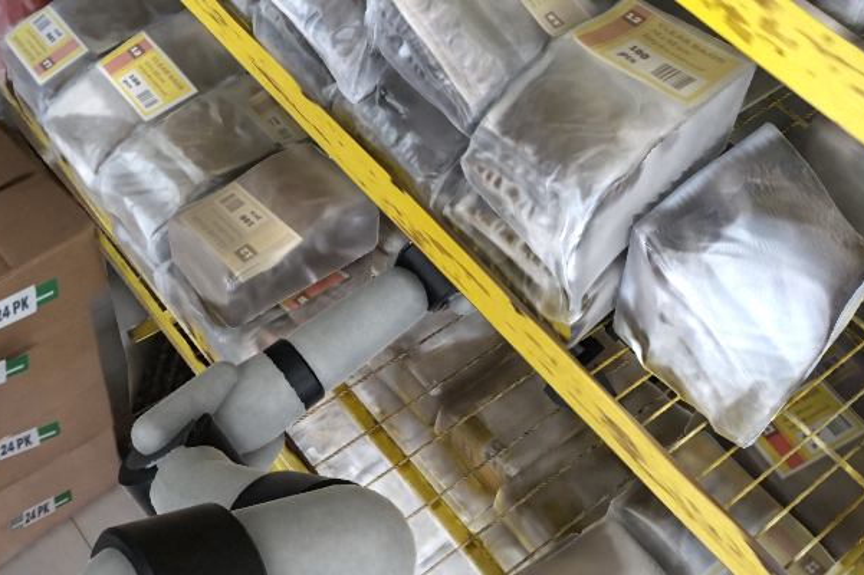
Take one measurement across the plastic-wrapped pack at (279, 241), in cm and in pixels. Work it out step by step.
Real size ≈ 12.1 cm
Endpoints: (241, 175), (306, 287)
Size in pixels = sqrt((306 - 241)^2 + (287 - 175)^2) = 129 px
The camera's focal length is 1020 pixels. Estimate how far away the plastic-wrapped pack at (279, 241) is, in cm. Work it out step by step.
Distance = focal length * real size / size in pixels = 1020 * 12.1 / 129 = 95.7 cm
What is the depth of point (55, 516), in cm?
183.8
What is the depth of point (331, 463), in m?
1.117
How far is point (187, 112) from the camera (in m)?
1.019
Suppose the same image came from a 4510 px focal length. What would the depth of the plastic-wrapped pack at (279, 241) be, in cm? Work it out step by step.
Distance = focal length * real size / size in pixels = 4510 * 12.1 / 129 = 423.0 cm
